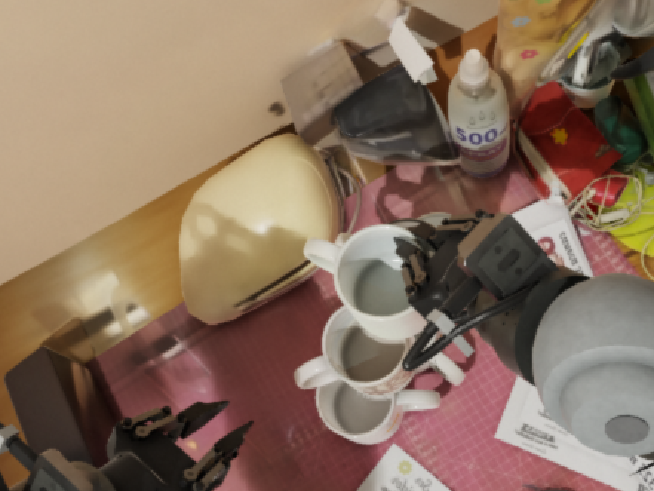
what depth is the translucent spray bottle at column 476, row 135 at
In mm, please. Around 1009 mm.
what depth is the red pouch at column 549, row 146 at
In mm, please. Around 1100 mm.
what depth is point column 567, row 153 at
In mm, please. Around 1084 mm.
